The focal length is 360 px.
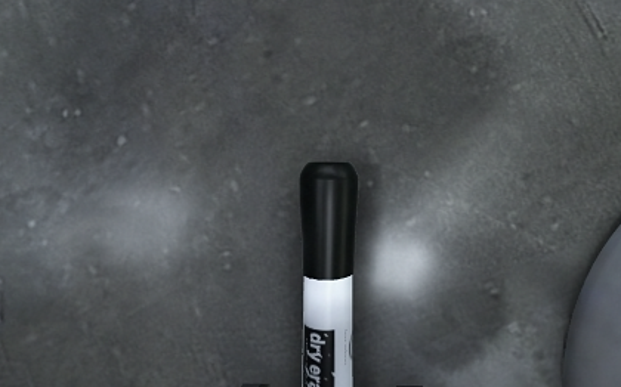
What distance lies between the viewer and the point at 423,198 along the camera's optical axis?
0.121m

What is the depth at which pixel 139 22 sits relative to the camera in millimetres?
131

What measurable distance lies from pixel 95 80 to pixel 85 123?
0.016m

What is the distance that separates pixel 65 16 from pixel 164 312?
110 millimetres

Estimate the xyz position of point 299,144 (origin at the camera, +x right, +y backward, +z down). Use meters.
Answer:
(-0.002, -0.126, -0.019)

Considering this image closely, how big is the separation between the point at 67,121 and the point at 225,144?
0.056 m

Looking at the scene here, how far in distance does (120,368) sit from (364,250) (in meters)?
0.089

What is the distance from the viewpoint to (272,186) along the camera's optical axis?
12.8 cm

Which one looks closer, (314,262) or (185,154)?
(314,262)

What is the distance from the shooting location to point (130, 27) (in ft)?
0.430

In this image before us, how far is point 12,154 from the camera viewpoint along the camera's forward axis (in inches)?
5.50

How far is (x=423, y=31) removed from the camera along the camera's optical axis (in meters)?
0.117

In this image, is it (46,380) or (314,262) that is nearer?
(314,262)

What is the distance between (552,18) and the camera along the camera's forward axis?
110 millimetres

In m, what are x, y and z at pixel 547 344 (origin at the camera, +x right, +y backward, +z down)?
(0.081, -0.119, 0.049)

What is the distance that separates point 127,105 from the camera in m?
0.133
